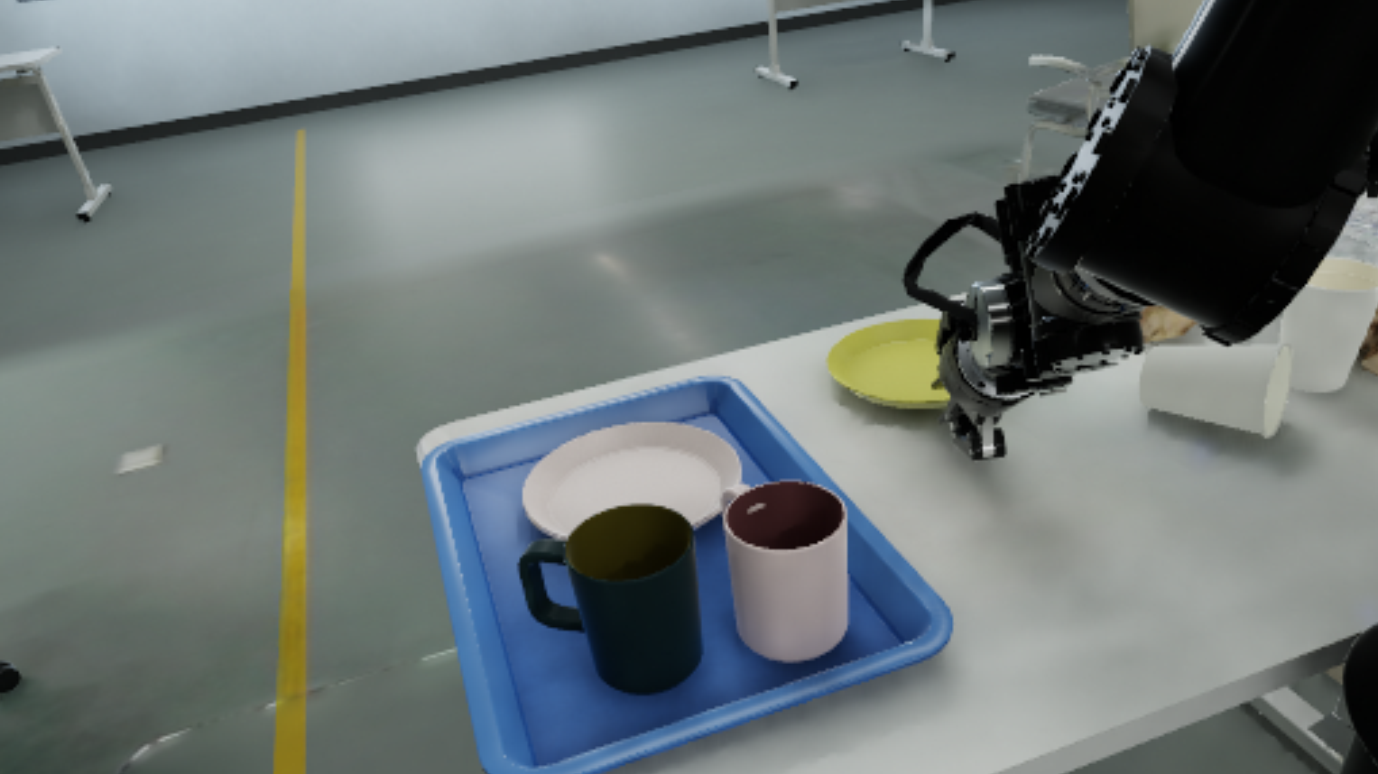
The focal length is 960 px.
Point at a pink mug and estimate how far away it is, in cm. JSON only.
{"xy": [781, 588], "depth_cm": 60.1}
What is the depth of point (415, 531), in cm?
216.8
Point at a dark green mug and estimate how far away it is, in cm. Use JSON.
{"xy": [607, 569], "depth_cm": 65.2}
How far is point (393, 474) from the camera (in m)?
2.392
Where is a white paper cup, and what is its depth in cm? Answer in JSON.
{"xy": [1197, 377], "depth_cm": 80.4}
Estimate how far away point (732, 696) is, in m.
0.619
